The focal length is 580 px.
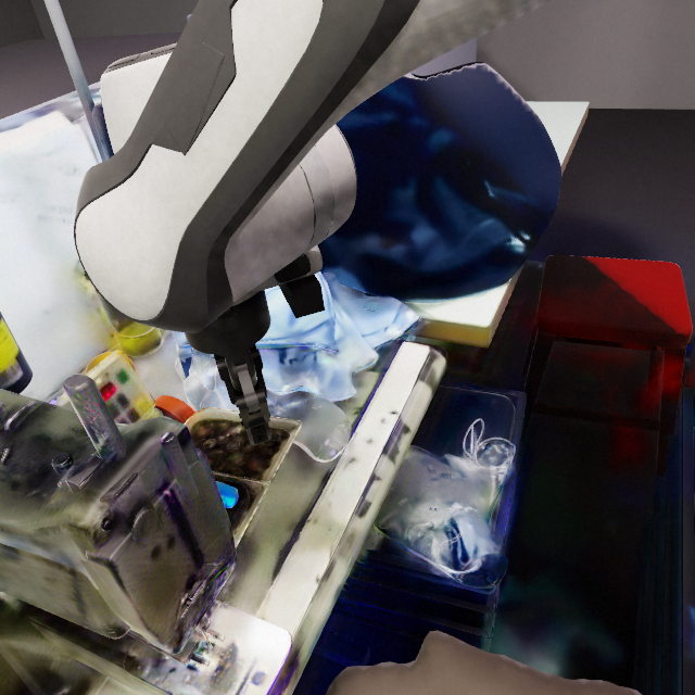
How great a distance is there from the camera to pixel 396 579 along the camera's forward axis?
1.17 metres

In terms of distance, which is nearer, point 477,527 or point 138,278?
point 138,278

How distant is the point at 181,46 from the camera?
219mm

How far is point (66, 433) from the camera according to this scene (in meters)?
0.34

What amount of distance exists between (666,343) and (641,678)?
70.0 cm

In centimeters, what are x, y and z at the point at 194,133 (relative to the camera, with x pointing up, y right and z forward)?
(8.5, -6.1, 23.0)

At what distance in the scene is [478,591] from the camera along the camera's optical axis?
1.07 metres

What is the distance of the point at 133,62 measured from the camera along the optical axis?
350mm

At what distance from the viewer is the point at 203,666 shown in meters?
0.40

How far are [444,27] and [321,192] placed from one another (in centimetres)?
15.7

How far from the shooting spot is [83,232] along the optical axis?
294mm

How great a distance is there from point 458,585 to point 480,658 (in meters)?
0.46

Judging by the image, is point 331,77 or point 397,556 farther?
point 397,556

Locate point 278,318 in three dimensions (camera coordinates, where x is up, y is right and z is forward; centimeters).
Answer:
(3.8, -9.0, 75.7)

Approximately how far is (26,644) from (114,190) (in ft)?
1.24

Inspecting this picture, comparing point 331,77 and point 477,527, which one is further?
point 477,527

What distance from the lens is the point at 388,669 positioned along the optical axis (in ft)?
2.10

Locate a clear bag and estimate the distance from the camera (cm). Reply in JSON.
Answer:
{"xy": [454, 497], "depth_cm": 110.9}
